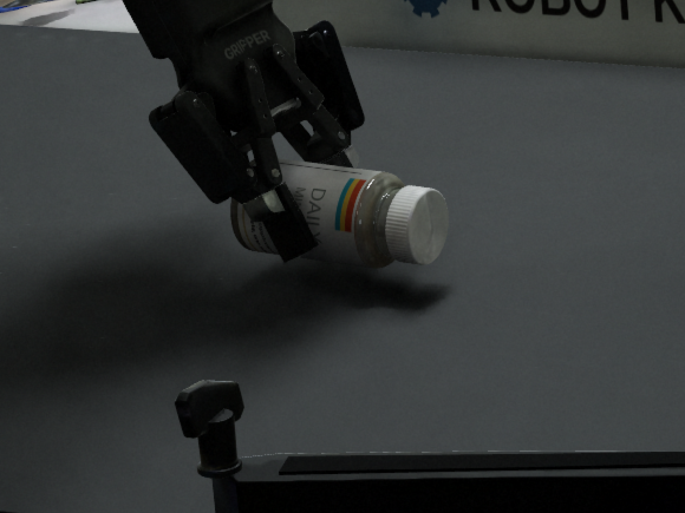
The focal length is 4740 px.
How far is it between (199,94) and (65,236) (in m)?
0.193

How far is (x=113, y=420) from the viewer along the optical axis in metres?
2.320

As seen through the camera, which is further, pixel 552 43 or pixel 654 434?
pixel 552 43

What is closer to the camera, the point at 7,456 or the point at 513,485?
the point at 513,485

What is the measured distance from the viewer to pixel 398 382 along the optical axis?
2.336 m

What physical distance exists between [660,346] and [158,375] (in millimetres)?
251

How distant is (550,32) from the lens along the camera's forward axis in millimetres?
2813

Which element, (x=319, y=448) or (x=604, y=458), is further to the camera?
(x=319, y=448)

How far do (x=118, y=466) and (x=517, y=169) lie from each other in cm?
43.8

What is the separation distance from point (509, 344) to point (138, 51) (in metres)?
0.581

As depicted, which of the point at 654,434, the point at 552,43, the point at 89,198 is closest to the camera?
the point at 654,434

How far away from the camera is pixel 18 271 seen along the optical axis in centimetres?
253.3

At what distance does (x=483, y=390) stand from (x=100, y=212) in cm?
36.9

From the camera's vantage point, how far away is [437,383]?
7.645 feet

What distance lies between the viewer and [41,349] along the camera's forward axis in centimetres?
242.0

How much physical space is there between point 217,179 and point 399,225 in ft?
0.315

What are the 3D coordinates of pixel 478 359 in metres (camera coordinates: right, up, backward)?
(0.068, -0.051, -2.357)

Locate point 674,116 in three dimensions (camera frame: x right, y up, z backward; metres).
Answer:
(0.188, 0.080, -2.685)

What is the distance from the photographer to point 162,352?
2403 mm

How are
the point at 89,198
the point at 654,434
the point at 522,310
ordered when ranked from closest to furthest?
the point at 654,434
the point at 522,310
the point at 89,198

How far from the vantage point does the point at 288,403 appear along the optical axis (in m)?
2.322

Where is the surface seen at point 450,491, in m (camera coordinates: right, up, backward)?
(0.046, -0.101, -2.037)

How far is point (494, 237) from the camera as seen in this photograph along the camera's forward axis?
2.521m
